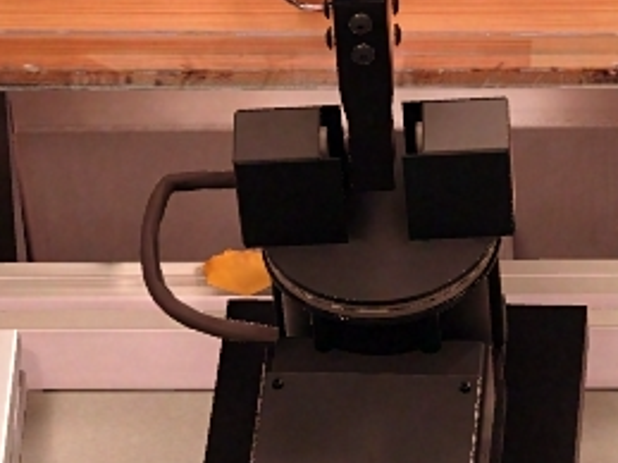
Seen from the camera, the spot at pixel column 445, row 180 lies at a depth of 2.17 m.
Relative to the camera, the spot at pixel column 168, row 421 sits at a depth of 2.36 m.
Relative to the camera, the spot at pixel column 495, row 445 sits at a depth of 2.21 m.
The range from the camera to the spot at pixel column 320, row 268 is 2.19 m.
The depth of the spot at pixel column 382, row 177 is 2.17 m.
